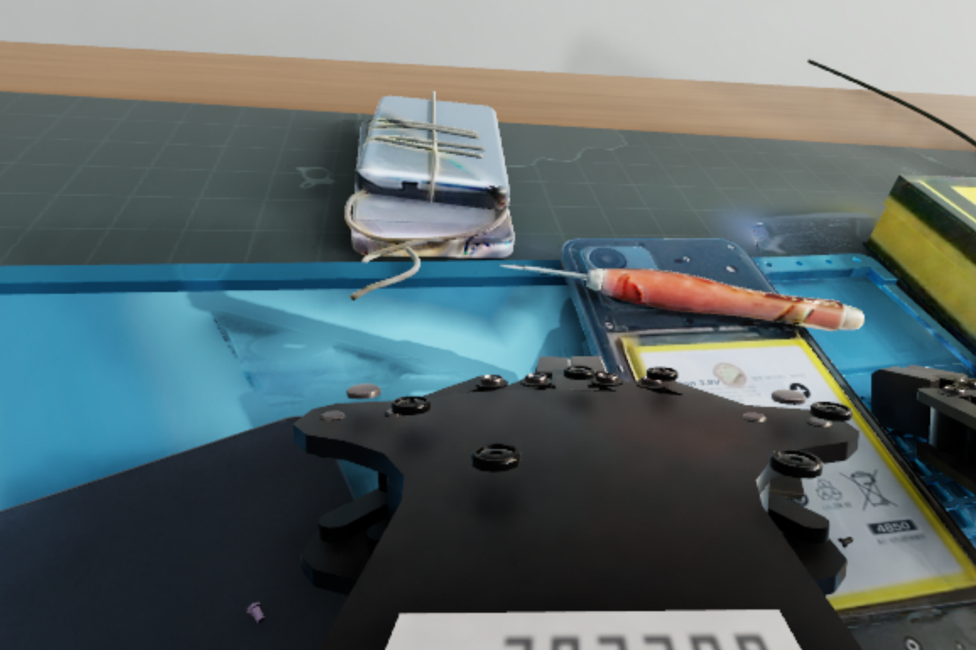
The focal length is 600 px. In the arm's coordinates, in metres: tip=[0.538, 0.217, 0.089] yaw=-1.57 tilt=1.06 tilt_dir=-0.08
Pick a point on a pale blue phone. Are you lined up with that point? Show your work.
Pale blue phone: at (443, 152)
Spot straight below the gripper: (562, 407)
Error right in the picture ≈ -0.054 m
Error up in the picture ≈ 0.123 m
Picture right, in the arm's axes = (cos(yaw), sin(yaw)) = (cos(-1.57), sin(-1.57)) = (0.001, -1.000)
Picture up, in the arm's axes = (-sin(yaw), cos(yaw)) = (1.000, 0.001)
Move = error right × picture right + error up × picture up = -0.054 × (0.001, -1.000) + 0.123 × (1.000, 0.001) = (0.123, 0.054) m
New position = tip + move = (0.538, 0.217) + (0.123, 0.054) = (0.661, 0.271) m
Length of the move = √(0.123² + 0.054²) = 0.134 m
Lined up (within 0.02 m)? 0.134 ≥ 0.02, so no
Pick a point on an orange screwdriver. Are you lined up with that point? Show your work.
Orange screwdriver: at (666, 289)
Spot straight below the gripper: (562, 407)
Error right in the picture ≈ 0.031 m
Error up in the picture ≈ 0.034 m
Picture right, in the arm's axes = (cos(yaw), sin(yaw)) = (cos(-1.57), sin(-1.57)) = (0.001, -1.000)
Picture up, in the arm's axes = (-sin(yaw), cos(yaw)) = (1.000, 0.001)
Move = error right × picture right + error up × picture up = 0.031 × (0.001, -1.000) + 0.034 × (1.000, 0.001) = (0.034, -0.031) m
New position = tip + move = (0.538, 0.217) + (0.034, -0.031) = (0.572, 0.186) m
Length of the move = √(0.034² + (-0.031)²) = 0.046 m
Lined up (within 0.02 m)? 0.046 ≥ 0.02, so no
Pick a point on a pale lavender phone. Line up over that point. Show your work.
Pale lavender phone: at (441, 238)
Spot straight below the gripper: (562, 407)
Error right in the picture ≈ -0.046 m
Error up in the picture ≈ 0.068 m
Picture right, in the arm's axes = (cos(yaw), sin(yaw)) = (cos(-1.57), sin(-1.57)) = (0.001, -1.000)
Picture up, in the arm's axes = (-sin(yaw), cos(yaw)) = (1.000, 0.001)
Move = error right × picture right + error up × picture up = -0.046 × (0.001, -1.000) + 0.068 × (1.000, 0.001) = (0.068, 0.046) m
New position = tip + move = (0.538, 0.217) + (0.068, 0.046) = (0.606, 0.263) m
Length of the move = √(0.068² + 0.046²) = 0.082 m
Lined up already (within 0.02 m)? 0.082 ≥ 0.02, so no
